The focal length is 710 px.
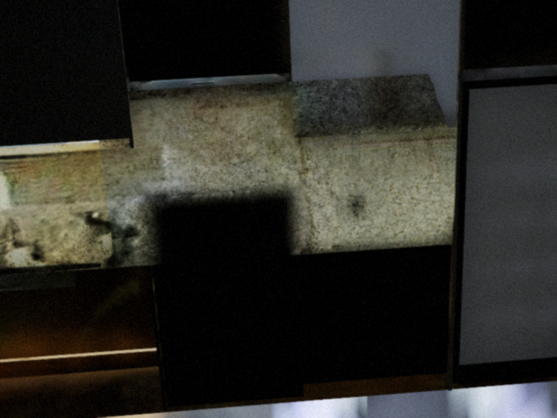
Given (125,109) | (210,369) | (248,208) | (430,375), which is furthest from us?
(430,375)

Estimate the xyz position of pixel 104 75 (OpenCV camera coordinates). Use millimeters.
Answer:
(-816, -626, 3314)

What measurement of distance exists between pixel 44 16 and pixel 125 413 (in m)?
2.146

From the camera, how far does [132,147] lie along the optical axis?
3.432 metres

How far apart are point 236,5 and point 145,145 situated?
79.8 cm

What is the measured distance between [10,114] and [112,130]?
0.473 m

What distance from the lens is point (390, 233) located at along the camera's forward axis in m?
3.694

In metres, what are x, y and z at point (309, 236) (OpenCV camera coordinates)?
(0.160, 0.141, 3.667)

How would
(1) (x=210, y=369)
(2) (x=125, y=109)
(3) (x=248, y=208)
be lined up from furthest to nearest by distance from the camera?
(1) (x=210, y=369)
(3) (x=248, y=208)
(2) (x=125, y=109)

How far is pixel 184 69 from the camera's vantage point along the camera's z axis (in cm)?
335.6

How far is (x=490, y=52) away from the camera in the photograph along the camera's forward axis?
3433mm

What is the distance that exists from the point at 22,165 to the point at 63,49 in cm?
61.4

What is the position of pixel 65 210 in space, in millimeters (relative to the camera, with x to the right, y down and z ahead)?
(-1063, 9, 3537)

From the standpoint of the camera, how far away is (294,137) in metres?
3.497

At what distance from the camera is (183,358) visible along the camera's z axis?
384.9 cm

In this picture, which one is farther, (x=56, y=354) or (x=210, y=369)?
(x=56, y=354)

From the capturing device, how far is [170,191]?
11.617 feet

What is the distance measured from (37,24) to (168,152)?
32.67 inches

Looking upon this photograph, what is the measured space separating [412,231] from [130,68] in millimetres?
1639

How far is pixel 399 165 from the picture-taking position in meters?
3.580

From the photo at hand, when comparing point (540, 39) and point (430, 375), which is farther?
point (430, 375)

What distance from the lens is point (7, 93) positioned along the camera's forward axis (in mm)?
3307

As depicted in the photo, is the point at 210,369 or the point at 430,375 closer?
the point at 210,369
